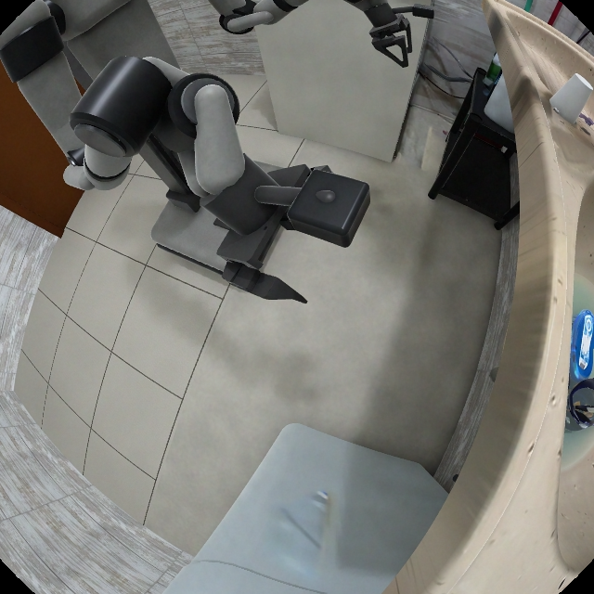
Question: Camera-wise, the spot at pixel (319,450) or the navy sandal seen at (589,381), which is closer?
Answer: That would be the navy sandal seen at (589,381).

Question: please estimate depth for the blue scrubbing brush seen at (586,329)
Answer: I'd say 23.4cm.

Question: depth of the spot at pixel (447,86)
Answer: It's roughly 100.3cm from the lens.

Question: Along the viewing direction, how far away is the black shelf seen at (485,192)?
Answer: Its depth is about 99.1cm.

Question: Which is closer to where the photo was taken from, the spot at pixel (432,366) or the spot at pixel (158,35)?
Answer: It's the spot at pixel (158,35).

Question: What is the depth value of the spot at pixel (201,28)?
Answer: About 105.9cm from the camera.

